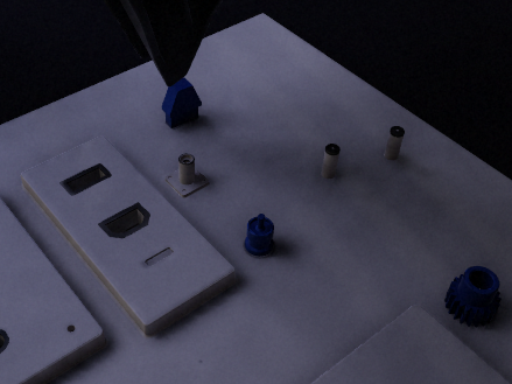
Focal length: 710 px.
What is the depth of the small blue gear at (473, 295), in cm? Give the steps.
Physical size ~ 2.7 cm
Endpoints: (459, 323), (488, 269)
Size in pixels = sqrt((488 - 459)**2 + (323 - 269)**2) = 61 px
Distance = focal length * physical size / size in pixels = 710 * 2.7 / 61 = 31.4 cm
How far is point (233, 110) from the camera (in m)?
0.42
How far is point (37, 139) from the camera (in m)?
0.40
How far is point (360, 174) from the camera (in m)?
0.38
